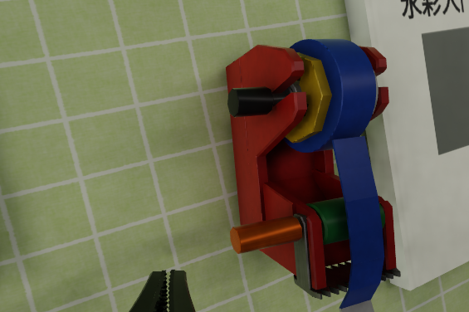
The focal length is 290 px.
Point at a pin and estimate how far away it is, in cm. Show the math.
Pixel: (281, 226)
Opposite edges: (230, 241), (302, 227)
Span in pixels = √((302 − 230)² + (241 − 227)²) = 73 px
Physical span ≈ 3.6 cm
Distance from the camera = focal length × physical span ÷ span in pixels = 290 × 3.6 ÷ 73 = 14.3 cm
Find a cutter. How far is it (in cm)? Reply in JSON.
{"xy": [332, 275], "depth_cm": 15.6}
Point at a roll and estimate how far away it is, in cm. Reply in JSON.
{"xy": [355, 109], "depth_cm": 13.6}
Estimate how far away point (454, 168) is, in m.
0.26
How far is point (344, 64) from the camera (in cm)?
13.4
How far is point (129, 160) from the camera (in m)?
0.20
